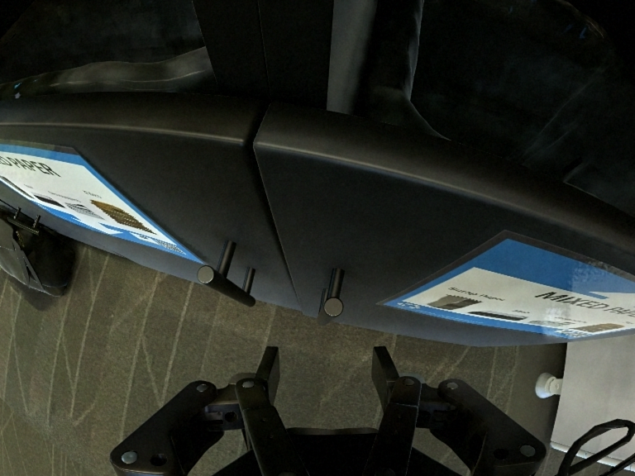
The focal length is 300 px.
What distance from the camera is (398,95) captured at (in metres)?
0.149

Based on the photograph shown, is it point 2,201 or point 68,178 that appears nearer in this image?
point 68,178

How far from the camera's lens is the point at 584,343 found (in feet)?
1.923

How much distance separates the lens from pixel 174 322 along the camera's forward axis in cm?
71.6

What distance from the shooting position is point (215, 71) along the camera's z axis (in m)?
0.088

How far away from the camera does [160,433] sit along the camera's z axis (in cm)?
7.7

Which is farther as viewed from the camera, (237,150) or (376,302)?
(376,302)

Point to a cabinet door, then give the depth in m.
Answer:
[352,209], 0.115 m

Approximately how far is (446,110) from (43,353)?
1.290 metres

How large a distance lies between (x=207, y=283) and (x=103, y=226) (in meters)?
0.206

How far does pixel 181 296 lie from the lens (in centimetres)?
74.0

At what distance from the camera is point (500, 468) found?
0.060 metres

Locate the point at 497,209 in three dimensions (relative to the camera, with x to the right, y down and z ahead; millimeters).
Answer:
(59, -9, 88)

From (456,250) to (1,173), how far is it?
1.332 feet

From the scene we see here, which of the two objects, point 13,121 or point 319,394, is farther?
point 319,394

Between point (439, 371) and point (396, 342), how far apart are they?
144 mm

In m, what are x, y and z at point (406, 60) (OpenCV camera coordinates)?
(0.056, -0.113, 0.166)

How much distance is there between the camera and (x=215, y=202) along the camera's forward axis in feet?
0.467
